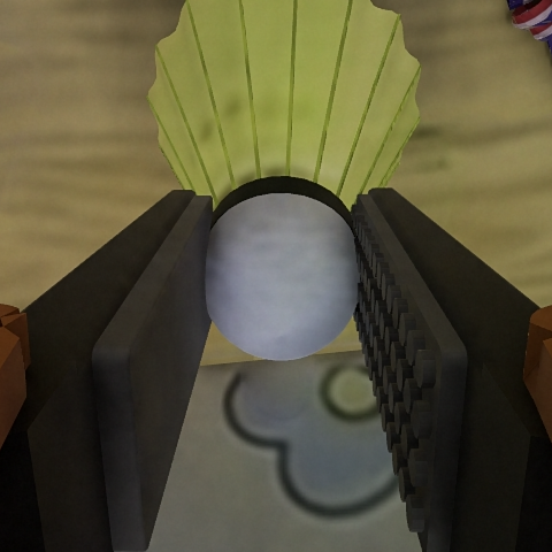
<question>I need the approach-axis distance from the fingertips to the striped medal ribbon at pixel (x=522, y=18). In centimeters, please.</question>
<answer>~6.8 cm</answer>
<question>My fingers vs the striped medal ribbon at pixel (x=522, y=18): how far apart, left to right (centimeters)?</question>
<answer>5.9 cm right</answer>
